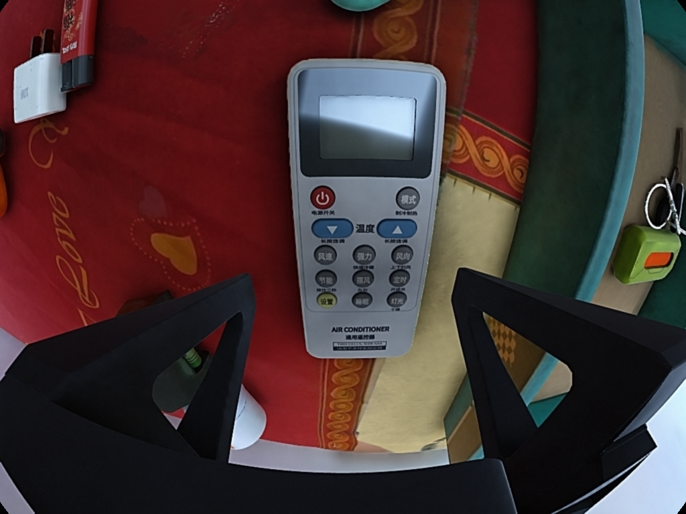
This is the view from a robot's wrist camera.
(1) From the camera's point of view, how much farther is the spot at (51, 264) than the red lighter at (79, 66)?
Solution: Approx. 6.2 cm
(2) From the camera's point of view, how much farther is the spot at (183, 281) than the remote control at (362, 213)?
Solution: Approx. 3.3 cm
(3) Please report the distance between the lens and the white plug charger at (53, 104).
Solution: Approx. 7.5 cm
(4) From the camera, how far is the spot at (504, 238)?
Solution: Approx. 12.7 cm
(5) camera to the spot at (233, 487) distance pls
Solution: Approx. 1.8 cm
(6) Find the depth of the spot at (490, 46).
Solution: Approx. 8.5 cm
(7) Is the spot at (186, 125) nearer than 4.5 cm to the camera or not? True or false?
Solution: False
